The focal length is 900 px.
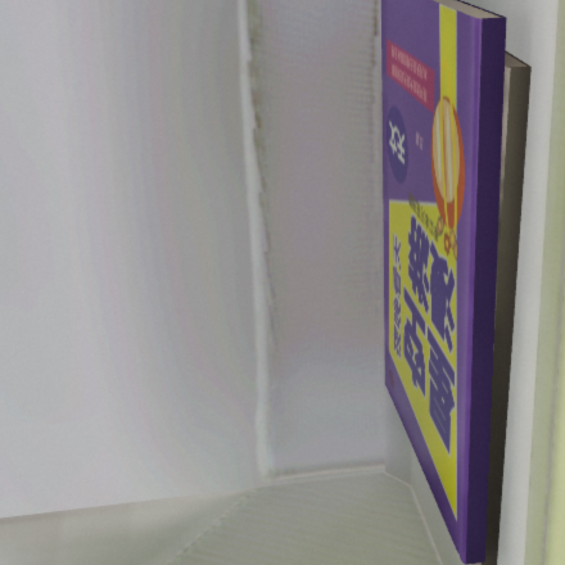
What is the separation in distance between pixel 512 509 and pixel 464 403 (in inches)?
1.85

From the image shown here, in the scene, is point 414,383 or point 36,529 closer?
point 414,383

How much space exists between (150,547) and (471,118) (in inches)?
12.34

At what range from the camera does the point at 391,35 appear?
0.391m

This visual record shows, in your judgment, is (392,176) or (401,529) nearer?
(392,176)

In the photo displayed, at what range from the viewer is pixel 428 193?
13.89 inches

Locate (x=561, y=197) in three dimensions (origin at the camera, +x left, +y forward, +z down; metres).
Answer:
(-0.087, 0.276, -0.027)

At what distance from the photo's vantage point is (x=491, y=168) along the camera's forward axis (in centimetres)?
29.0

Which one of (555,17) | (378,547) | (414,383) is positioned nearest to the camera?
(555,17)

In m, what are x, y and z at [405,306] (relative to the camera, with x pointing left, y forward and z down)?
(-0.057, 0.416, 0.011)

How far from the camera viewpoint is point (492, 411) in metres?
0.333

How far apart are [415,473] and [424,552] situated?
5.1 centimetres

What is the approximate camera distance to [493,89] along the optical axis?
11.02 inches

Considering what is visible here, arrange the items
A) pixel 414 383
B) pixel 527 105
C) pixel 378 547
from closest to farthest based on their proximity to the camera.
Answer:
pixel 527 105 → pixel 414 383 → pixel 378 547

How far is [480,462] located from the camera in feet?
1.103

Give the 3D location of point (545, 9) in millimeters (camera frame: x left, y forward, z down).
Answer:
(-78, 262, -81)

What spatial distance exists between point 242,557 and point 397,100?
0.828ft

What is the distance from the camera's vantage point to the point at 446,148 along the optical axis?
321mm

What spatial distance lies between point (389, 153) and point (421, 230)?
0.062 metres

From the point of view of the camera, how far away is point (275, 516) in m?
0.511

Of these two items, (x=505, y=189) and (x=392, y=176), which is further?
(x=392, y=176)

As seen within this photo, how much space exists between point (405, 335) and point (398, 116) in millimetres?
103

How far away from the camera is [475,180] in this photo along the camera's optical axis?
29.2cm
